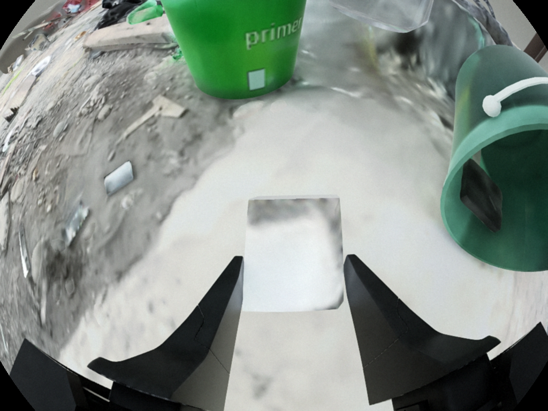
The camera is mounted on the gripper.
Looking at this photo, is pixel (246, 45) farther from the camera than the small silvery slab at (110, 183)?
no
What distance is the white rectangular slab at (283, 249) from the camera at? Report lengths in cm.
9.7
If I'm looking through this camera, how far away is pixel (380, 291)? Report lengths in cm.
7.4
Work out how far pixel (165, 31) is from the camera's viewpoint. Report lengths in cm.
30.5
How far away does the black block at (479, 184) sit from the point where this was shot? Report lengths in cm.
15.8
